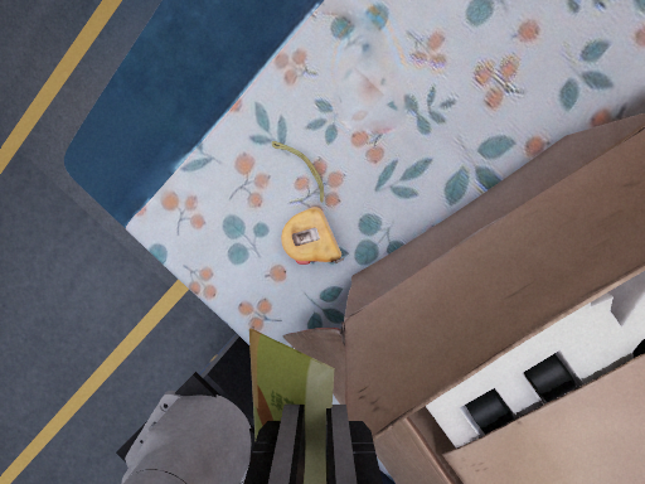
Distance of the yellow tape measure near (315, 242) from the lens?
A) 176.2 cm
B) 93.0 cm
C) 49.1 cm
C

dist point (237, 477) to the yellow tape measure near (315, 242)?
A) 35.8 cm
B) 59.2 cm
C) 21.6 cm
A

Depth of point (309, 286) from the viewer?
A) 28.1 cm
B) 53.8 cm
B

